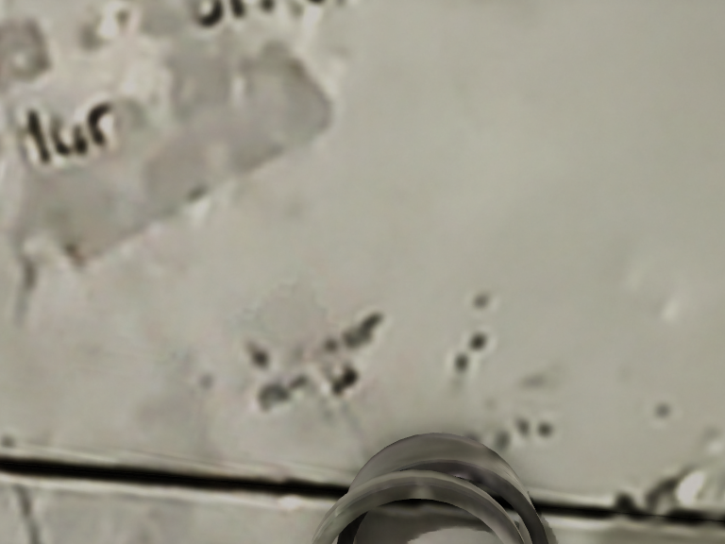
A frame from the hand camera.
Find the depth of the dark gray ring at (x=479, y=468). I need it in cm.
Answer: 11.3 cm
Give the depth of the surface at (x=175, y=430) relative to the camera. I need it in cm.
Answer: 12.9 cm
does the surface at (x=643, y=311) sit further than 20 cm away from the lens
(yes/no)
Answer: no
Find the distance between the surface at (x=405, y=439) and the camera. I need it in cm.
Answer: 12.7 cm
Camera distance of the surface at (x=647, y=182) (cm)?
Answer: 12.5 cm
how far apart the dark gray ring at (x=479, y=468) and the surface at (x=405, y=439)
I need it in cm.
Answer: 1.6 cm
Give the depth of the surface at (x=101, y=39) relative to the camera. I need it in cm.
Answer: 12.6 cm
